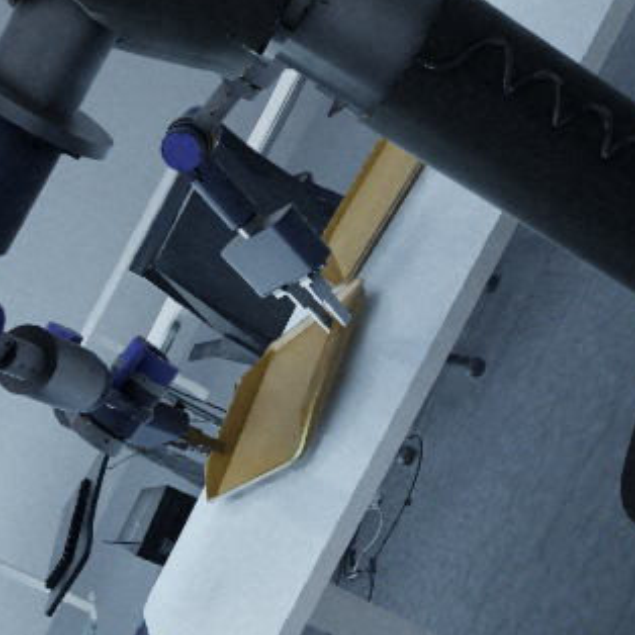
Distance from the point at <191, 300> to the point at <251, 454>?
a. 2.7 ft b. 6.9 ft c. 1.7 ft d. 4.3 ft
d. 4.3 ft
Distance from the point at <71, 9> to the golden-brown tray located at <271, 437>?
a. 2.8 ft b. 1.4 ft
a. 2.8 ft
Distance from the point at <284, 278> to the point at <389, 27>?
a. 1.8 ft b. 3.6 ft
a. 1.8 ft
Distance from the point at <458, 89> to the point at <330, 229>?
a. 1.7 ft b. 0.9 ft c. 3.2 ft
c. 3.2 ft
